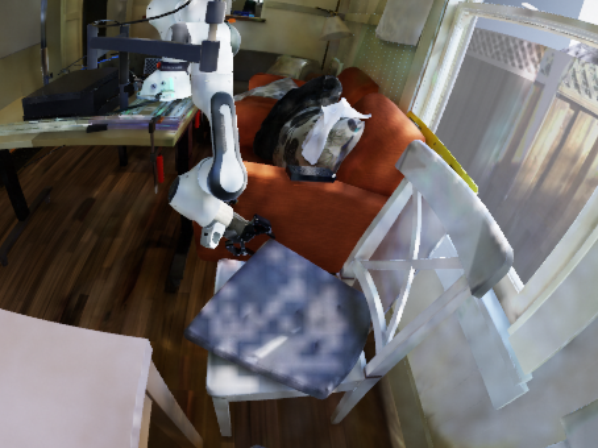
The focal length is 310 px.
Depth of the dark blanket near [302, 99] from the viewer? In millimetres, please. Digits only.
1174

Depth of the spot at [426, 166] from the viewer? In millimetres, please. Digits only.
663

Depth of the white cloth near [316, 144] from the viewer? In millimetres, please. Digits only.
1048

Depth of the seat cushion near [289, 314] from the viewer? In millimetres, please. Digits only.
763

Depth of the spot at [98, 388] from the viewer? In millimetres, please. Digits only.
311

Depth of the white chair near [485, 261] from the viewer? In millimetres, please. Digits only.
431

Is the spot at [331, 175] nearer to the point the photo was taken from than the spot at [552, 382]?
no

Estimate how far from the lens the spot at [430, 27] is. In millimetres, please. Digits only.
973

